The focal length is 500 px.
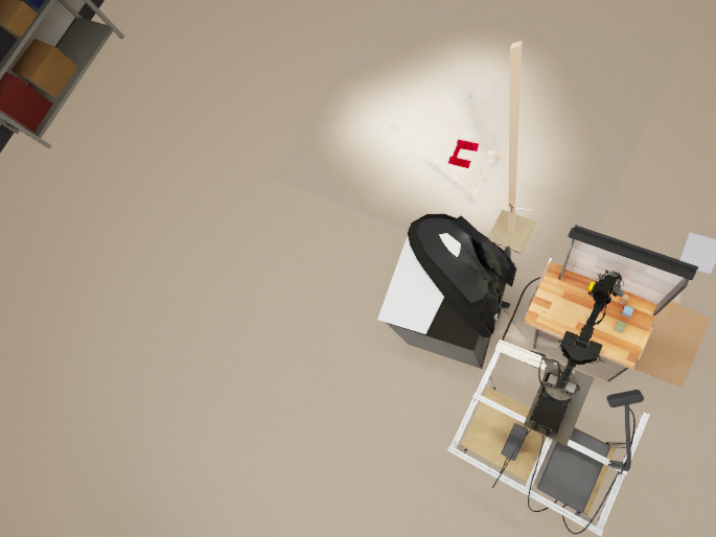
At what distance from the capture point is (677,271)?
1434 millimetres

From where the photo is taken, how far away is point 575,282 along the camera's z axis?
73.14 inches

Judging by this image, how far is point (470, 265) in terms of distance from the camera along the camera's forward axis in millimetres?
1988

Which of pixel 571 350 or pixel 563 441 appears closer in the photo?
pixel 571 350

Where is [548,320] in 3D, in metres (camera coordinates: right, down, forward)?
(0.702, 0.190, 1.842)

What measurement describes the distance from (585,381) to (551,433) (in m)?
0.213

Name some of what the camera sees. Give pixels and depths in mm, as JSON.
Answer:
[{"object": "storage bin", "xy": [420, 301], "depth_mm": 2055}, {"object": "black cloth", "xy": [479, 298], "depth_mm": 1922}]

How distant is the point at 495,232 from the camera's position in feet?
8.375

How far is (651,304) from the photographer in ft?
5.769

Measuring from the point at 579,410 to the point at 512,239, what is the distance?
1032 millimetres

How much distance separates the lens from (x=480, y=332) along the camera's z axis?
1937 mm

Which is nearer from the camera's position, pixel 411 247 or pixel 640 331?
pixel 640 331

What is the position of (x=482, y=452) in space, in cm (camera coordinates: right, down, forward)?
(52.5, 77.6, 209.6)

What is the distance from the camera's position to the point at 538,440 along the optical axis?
2.050 metres

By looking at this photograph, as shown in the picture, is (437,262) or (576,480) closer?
(576,480)

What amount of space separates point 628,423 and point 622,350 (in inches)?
17.09

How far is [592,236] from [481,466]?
866 millimetres

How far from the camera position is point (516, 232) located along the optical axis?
2.521 metres
